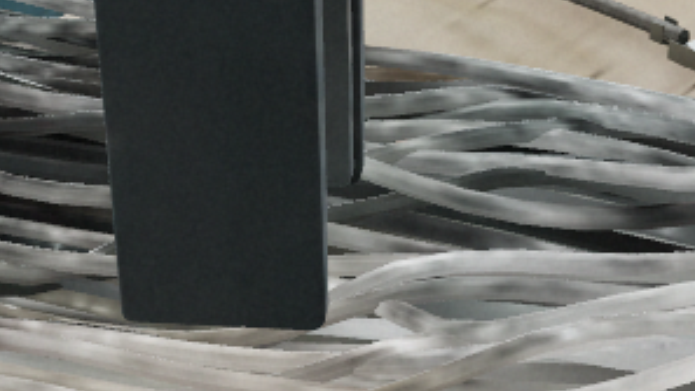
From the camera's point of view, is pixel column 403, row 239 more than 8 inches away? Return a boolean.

True

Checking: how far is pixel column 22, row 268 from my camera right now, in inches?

15.2

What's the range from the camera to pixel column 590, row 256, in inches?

14.2

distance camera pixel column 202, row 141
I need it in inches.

9.4

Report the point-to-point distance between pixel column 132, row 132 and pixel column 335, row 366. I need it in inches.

4.9

